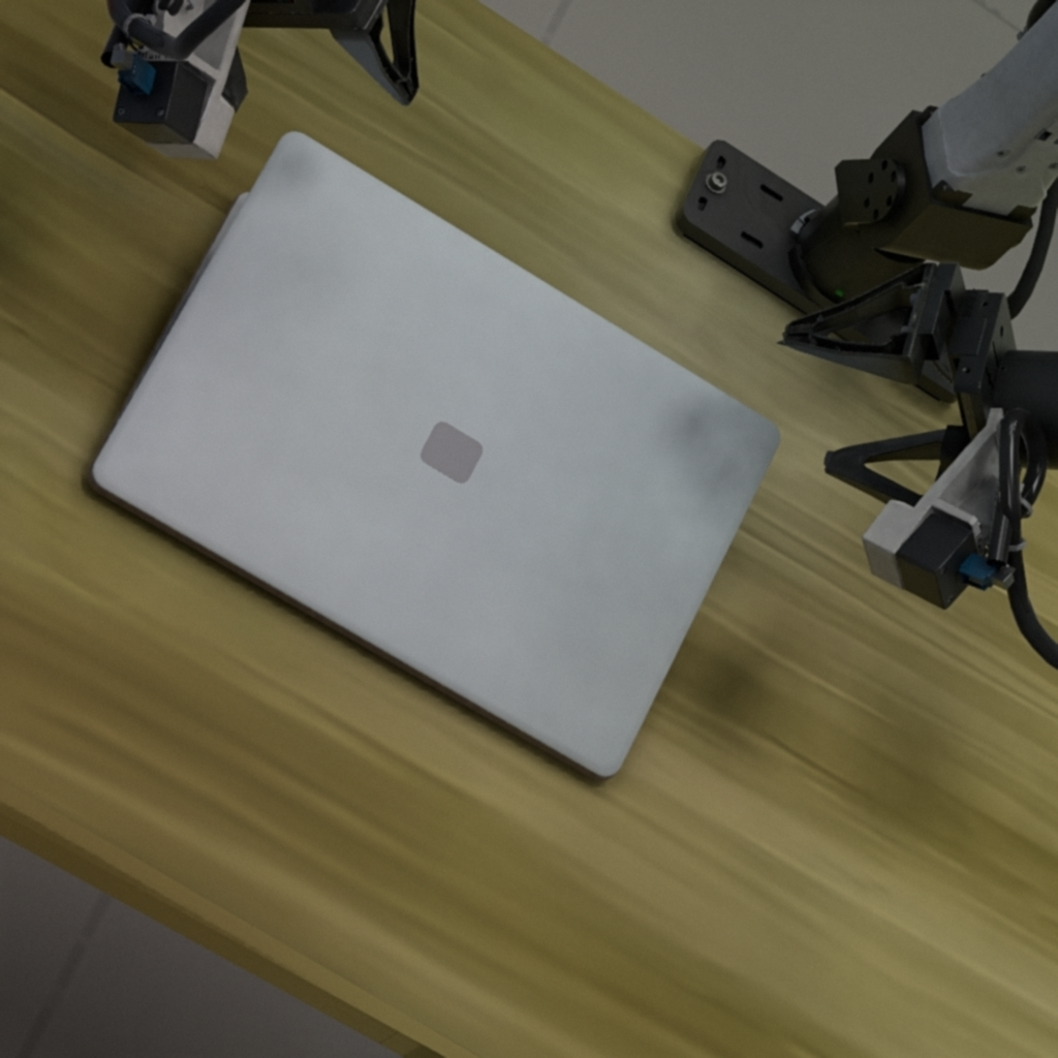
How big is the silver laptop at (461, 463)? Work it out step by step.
Real span ≈ 30.5 cm
Edges: (178, 300), (701, 602)
Span in pixels = √((701 − 178)² + (602 − 300)²) = 604 px
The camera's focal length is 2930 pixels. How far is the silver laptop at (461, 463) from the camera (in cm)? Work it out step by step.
Depth = focal length × real span ÷ span in pixels = 2930 × 30.5 ÷ 604 = 148.0 cm
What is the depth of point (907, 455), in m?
1.49
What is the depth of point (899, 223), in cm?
156.9
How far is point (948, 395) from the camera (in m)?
1.69
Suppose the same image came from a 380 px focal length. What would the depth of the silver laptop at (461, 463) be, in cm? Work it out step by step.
Depth = focal length × real span ÷ span in pixels = 380 × 30.5 ÷ 604 = 19.2 cm
